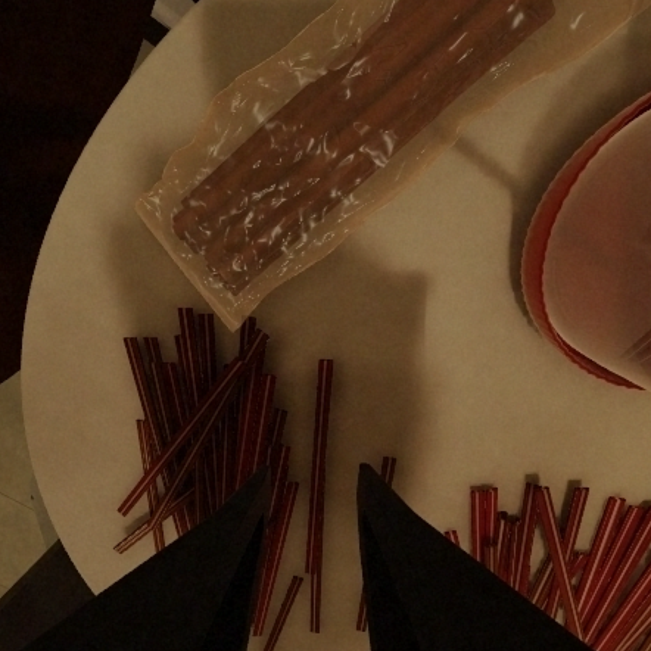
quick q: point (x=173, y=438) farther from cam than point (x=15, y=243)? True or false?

false

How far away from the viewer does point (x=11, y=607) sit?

28.5 cm

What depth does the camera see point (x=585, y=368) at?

11.2 cm

